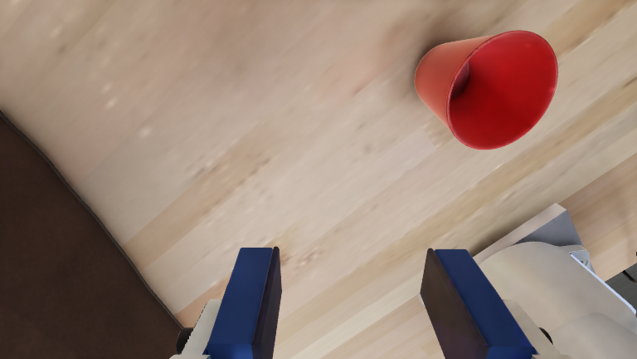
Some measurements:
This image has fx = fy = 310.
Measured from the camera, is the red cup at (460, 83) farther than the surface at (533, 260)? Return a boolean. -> false
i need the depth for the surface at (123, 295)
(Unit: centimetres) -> 29.3 cm
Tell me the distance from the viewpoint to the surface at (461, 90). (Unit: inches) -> 11.2 in
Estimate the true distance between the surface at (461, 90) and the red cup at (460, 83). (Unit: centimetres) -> 0.7 cm
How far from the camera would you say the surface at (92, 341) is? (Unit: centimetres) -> 24.0 cm
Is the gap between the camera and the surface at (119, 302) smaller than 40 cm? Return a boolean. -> true
